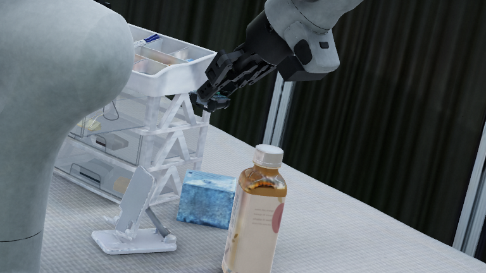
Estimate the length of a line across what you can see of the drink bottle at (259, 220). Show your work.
Physical span ≈ 6.8 cm
Opposite edges: (231, 215), (280, 224)
Span in pixels = √((280 - 231)² + (224 - 215)²) = 50 px
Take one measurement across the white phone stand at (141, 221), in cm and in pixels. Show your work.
Physical span ≈ 9.8 cm
Opposite edges: (119, 206), (176, 245)
Span in pixels = √((176 - 119)² + (245 - 206)²) = 69 px
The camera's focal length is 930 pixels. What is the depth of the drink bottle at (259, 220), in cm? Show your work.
Distance from the camera = focal length · physical span / span in pixels = 930 · 6.8 / 50 = 126.5 cm
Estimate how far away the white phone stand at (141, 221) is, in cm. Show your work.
Distance from the camera = focal length · physical span / span in pixels = 930 · 9.8 / 69 = 132.1 cm
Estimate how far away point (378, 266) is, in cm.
138.7
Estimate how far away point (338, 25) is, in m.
2.12
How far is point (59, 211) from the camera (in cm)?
137.1
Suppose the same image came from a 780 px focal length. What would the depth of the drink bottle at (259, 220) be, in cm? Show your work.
Distance from the camera = focal length · physical span / span in pixels = 780 · 6.8 / 50 = 106.1 cm
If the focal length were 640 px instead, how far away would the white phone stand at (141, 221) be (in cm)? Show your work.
Distance from the camera = focal length · physical span / span in pixels = 640 · 9.8 / 69 = 90.9 cm
